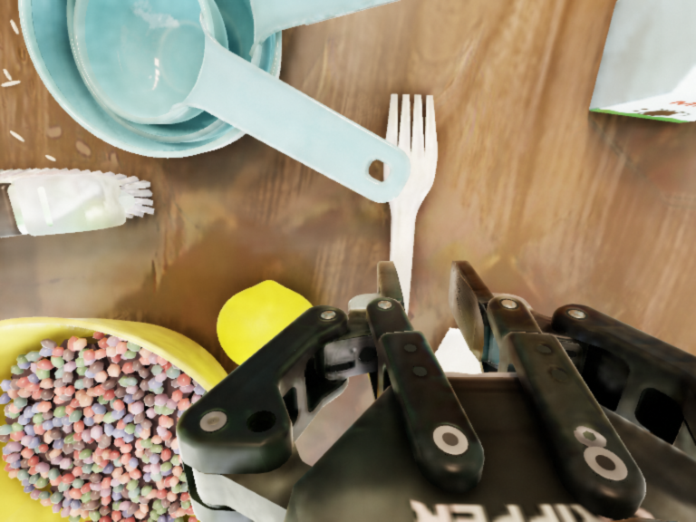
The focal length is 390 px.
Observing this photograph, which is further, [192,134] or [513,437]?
[192,134]

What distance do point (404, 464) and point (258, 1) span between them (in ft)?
0.495

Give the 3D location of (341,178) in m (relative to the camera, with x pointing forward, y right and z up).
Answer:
(0.144, -0.003, 0.031)

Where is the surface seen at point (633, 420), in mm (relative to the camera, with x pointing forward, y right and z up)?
(105, 77, -43)

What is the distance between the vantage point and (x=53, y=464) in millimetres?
221

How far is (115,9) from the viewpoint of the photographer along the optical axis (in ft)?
0.530

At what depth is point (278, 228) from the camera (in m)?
0.217

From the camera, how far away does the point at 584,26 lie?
0.632ft

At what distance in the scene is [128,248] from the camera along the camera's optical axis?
0.219m

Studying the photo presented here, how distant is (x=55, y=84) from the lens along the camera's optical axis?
14.5cm

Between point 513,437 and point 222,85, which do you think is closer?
point 513,437

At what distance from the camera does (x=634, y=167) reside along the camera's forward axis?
0.687 feet

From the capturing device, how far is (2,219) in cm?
15.2

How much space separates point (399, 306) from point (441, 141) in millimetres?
119

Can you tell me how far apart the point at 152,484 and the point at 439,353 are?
0.184 meters

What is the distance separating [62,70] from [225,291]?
125 millimetres

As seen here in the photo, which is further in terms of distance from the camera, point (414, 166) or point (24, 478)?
point (24, 478)
